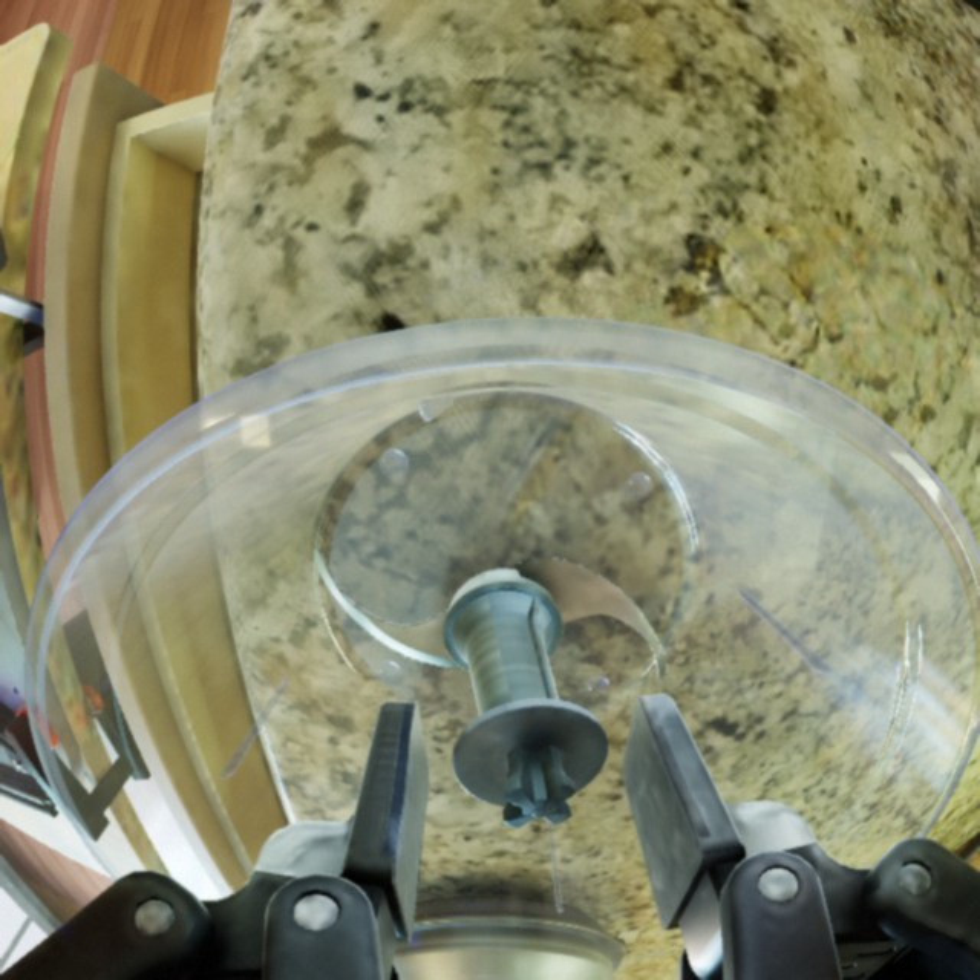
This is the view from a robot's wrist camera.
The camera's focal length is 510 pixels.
Which way should you move, and how far in each direction, so you point directly at point (210, 215)?
Slide 3.6 inches to the left and 4.5 inches up.
Which way should you move, and how far in each direction, so you point directly at point (391, 199)?
Slide 1.3 inches to the left and 4.3 inches up.
Which way should you move, and how far in each direction, so you point directly at point (333, 189)?
Slide 2.0 inches to the left and 4.5 inches up.
How much does the wrist need to advance for the fingertips to be even with point (210, 215)?
I'd say 2.6 inches.
6 inches forward along the gripper axis — would that still leave it short of point (333, 189)?
no
